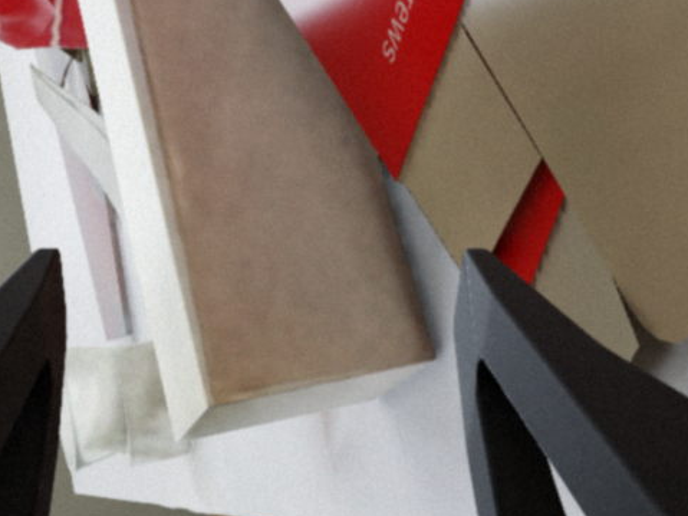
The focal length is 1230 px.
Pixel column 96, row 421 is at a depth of 87 cm.
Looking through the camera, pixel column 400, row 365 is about 43 cm away.
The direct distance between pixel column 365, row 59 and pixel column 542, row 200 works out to 9 cm.
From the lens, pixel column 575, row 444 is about 12 cm away.
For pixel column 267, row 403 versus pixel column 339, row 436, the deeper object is pixel column 339, row 436.
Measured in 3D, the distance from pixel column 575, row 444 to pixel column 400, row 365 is 31 cm.
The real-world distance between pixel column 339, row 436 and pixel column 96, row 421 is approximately 35 cm.
